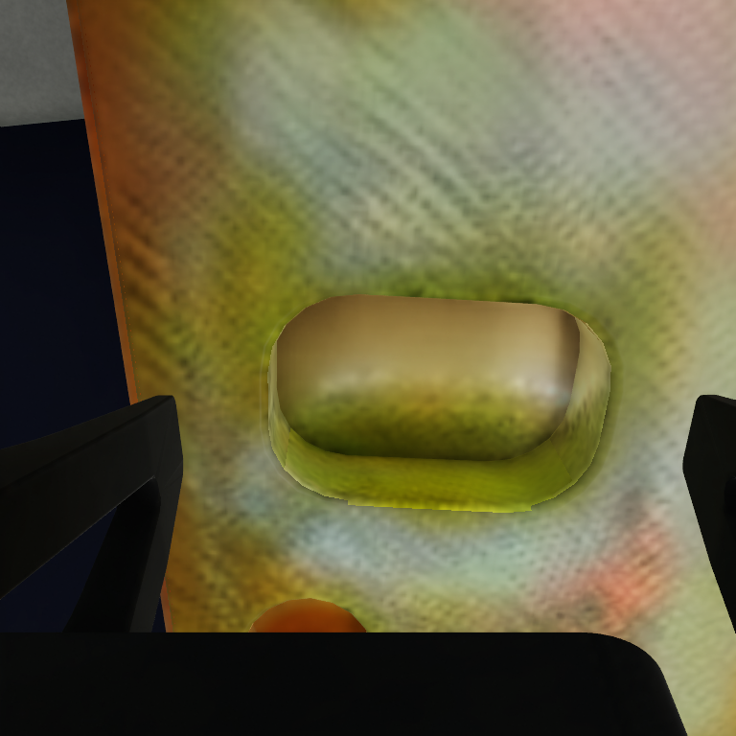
(1) Range to the spot at pixel column 173, row 515?
[a] 0.077 m [b] 0.047 m [c] 0.124 m
Solution: [c] 0.124 m
(2) Measure the spot at pixel column 142, row 38 to the spot at pixel column 19, row 684, straight line.
[a] 0.264 m [b] 0.141 m
Solution: [b] 0.141 m
(3) If you measured straight from the spot at pixel column 208, row 253 to the spot at pixel column 451, row 572 with a ruler, what would you get?
[a] 0.064 m [b] 0.106 m
Solution: [b] 0.106 m
(4) What's the depth of the spot at pixel column 208, row 253 in this frame?
[a] 0.363 m [b] 0.086 m [c] 0.746 m [d] 0.177 m
Solution: [d] 0.177 m
